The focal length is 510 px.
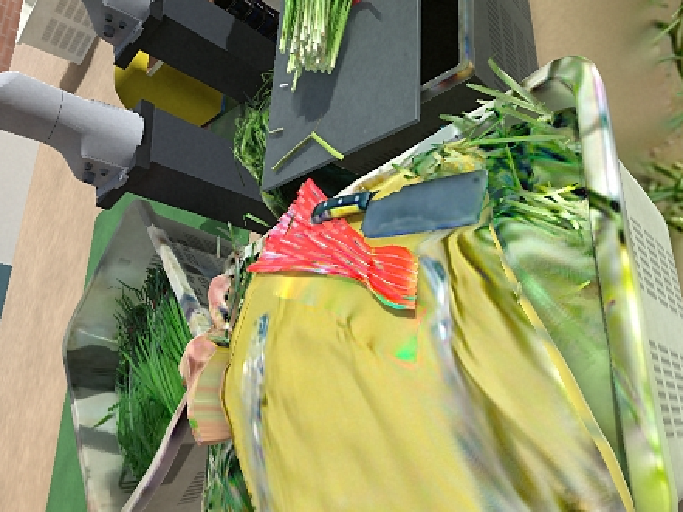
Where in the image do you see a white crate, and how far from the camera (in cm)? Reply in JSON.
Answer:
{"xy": [652, 314], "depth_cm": 49.3}

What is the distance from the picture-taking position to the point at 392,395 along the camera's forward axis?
46.7 centimetres

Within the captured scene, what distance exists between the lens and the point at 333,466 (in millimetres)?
509

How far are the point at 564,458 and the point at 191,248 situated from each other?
105.6 centimetres

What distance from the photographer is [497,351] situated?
1.265 ft

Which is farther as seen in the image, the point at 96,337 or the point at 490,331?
the point at 96,337

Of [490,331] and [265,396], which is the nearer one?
[490,331]

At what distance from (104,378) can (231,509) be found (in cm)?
83.2

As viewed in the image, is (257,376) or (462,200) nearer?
(462,200)

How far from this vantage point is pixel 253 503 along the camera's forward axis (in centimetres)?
62.6

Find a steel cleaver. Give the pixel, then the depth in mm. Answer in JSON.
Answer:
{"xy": [449, 211], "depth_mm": 510}

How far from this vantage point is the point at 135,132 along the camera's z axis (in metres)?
1.142

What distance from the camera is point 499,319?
1.292 ft

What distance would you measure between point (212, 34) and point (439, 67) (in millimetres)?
625

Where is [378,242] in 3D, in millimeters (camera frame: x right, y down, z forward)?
(45, -15, 577)

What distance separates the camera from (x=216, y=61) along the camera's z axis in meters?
1.446

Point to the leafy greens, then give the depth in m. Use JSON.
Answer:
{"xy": [533, 160], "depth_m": 0.472}

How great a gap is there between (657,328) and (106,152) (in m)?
1.053

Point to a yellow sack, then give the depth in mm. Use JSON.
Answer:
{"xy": [329, 409], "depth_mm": 528}

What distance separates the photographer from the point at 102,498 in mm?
1069

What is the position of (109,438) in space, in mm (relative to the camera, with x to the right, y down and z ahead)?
(-502, 407, 1208)
